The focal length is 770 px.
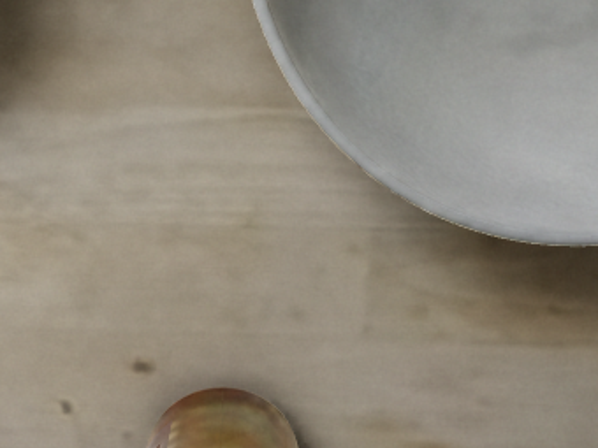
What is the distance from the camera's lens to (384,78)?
0.193 meters

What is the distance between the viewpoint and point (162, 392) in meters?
0.231

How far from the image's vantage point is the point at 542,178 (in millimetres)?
190

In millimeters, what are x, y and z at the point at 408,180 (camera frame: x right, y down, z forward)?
(23, -9, 170)

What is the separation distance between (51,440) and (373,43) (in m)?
0.152

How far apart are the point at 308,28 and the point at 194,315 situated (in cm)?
9.2

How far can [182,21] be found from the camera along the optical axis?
0.673ft

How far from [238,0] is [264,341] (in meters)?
0.098

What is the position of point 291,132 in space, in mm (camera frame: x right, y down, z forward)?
(-2, -25, 215)

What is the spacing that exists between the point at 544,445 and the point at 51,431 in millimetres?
152

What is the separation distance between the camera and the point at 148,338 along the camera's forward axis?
0.742 ft

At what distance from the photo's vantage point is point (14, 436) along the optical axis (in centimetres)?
23.1

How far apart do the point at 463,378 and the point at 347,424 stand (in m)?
0.037

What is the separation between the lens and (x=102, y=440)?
0.233 metres

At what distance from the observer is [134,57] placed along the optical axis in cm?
20.6

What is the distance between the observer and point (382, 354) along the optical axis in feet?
0.763

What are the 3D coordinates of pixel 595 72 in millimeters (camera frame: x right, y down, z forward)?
(74, -38, 204)
